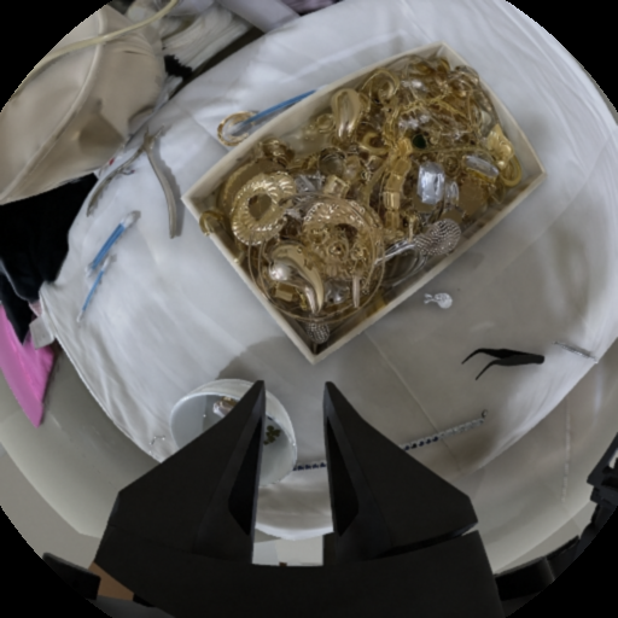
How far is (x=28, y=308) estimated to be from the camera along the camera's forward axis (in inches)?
7.11

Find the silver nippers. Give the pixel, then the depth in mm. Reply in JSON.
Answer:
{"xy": [151, 138], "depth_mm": 125}

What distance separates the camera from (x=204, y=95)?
0.122m

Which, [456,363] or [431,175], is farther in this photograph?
[456,363]

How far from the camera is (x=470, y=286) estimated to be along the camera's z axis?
145 mm

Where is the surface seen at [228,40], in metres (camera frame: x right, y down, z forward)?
(-0.069, -0.233, 0.120)

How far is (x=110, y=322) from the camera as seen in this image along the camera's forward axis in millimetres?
164

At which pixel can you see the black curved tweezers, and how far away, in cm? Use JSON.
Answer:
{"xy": [520, 356], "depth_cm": 14.4}

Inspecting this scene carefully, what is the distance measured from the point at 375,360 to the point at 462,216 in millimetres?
109

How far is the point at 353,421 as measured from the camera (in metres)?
0.069

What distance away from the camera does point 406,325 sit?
6.04 inches

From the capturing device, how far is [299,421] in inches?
6.80

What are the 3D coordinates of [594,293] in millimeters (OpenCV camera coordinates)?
(292, -15, 137)

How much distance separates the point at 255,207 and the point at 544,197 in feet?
0.726

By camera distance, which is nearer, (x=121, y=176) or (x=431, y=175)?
(x=431, y=175)

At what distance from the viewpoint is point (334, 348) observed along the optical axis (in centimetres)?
13.8

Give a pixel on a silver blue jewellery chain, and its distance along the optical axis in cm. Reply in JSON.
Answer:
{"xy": [418, 443], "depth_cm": 17.1}

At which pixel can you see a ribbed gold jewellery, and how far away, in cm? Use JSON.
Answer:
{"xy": [240, 222], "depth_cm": 12.9}

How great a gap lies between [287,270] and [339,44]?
0.564ft

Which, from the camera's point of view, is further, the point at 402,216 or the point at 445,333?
the point at 445,333

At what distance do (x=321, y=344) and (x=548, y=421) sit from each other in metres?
0.352

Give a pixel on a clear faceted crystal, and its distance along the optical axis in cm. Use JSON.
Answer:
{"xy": [427, 184], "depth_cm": 11.5}
